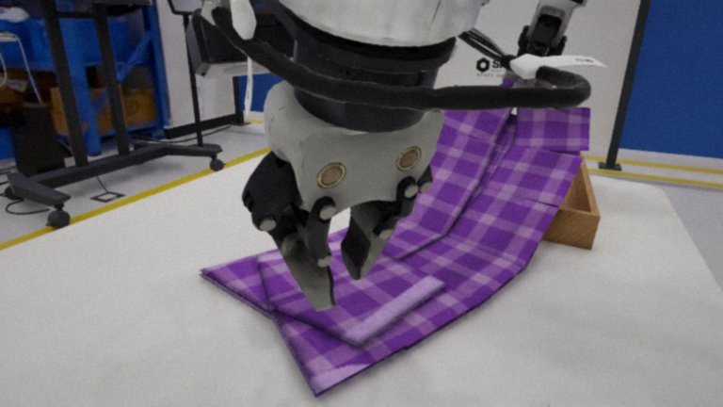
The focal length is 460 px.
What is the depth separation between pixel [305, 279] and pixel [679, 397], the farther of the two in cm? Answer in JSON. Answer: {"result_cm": 7}
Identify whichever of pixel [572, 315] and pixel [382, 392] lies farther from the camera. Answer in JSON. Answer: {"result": "pixel [572, 315]"}
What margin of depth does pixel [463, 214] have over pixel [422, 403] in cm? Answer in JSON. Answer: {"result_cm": 21}
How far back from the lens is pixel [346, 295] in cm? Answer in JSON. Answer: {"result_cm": 35}
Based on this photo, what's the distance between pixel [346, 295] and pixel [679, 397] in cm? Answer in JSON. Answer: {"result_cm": 23}
